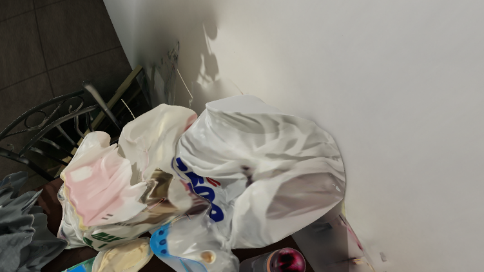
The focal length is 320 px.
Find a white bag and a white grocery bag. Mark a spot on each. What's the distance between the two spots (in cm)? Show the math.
White bag: at (243, 138), depth ≈ 62.0 cm
White grocery bag: at (99, 179), depth ≈ 62.5 cm
Offset in the image plane ≈ 33.4 cm
Depth offset = 62.5 - 62.0 = 0.5 cm
Total distance = √(offset in the image plane² + depth offset²) = √(33.4² + 0.5²) = 33.4 cm
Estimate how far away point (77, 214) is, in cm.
59.8
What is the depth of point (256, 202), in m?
0.603
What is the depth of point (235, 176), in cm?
61.3
